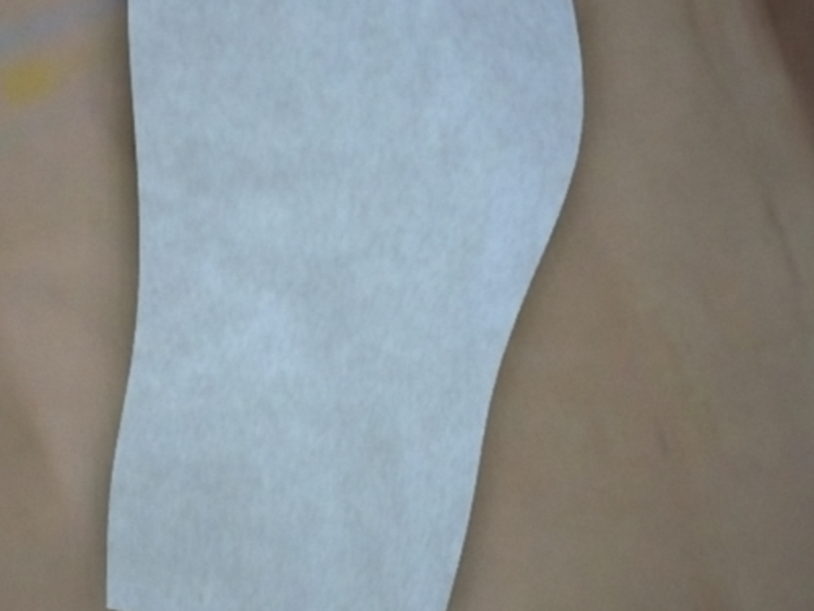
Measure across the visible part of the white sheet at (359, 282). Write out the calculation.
Actual size ≈ 5.6 cm
Opposite edges: (139, 268), (524, 294)
Size in the image = sqrt((524 - 139)^2 + (294 - 268)^2) = 386 px
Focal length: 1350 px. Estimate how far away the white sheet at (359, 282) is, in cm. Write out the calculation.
Depth = focal length * actual size / size in the image = 1350 * 5.6 / 386 = 19.6 cm
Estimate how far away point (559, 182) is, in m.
0.20
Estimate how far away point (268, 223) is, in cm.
19.4
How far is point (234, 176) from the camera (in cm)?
19.1
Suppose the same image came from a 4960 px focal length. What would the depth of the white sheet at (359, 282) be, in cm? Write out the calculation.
Depth = focal length * actual size / size in the image = 4960 * 5.6 / 386 = 72.0 cm
